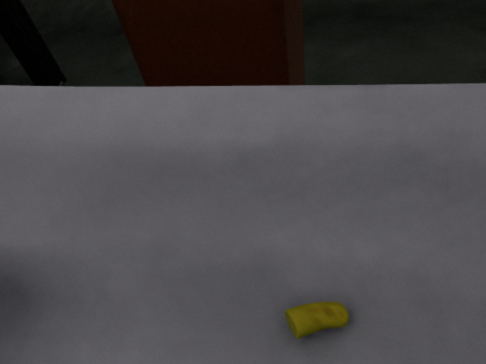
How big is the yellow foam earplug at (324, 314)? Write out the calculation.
Physical size ≈ 2.3 cm
Opposite edges: (288, 324), (346, 309)
Apparent size = √((346 − 288)² + (324 − 309)²) = 60 px
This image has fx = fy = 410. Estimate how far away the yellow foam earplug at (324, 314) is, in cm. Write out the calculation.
Distance from the camera = focal length × physical size / apparent size = 410 × 2.3 / 60 = 15.7 cm
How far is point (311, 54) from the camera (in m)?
1.35
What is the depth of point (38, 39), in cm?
138.4
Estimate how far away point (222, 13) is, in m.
0.31
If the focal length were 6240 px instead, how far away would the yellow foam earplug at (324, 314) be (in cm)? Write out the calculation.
Distance from the camera = focal length × physical size / apparent size = 6240 × 2.3 / 60 = 239.2 cm
